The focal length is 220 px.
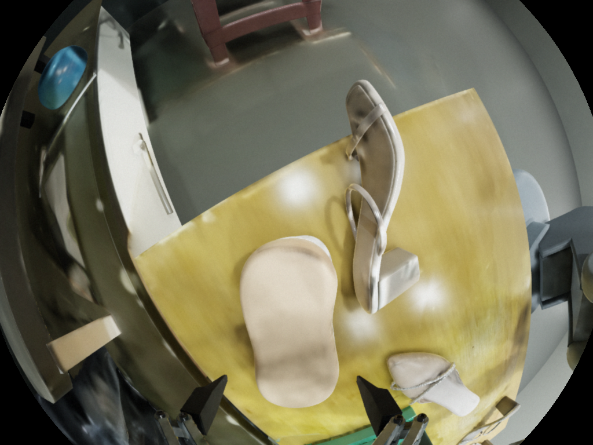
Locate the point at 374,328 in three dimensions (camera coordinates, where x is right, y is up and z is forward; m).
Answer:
(0.112, -0.152, 0.272)

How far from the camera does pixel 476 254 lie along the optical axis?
26.7 centimetres

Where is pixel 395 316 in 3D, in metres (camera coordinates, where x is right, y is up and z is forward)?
(0.144, -0.135, 0.272)

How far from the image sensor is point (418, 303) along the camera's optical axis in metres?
0.271

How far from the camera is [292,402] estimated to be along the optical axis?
0.242 metres

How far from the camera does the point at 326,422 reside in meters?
0.282

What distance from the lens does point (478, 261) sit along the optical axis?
0.268 metres

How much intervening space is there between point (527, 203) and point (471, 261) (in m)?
0.438

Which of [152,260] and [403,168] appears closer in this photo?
[403,168]

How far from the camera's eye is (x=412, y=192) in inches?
10.39

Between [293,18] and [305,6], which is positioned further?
[293,18]

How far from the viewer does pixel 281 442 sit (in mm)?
286

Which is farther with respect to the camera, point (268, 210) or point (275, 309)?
point (268, 210)

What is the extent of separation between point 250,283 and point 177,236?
14.9 centimetres

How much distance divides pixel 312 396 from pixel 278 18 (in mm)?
973

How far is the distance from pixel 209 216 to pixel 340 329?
23.5cm

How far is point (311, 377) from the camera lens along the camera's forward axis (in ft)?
0.730
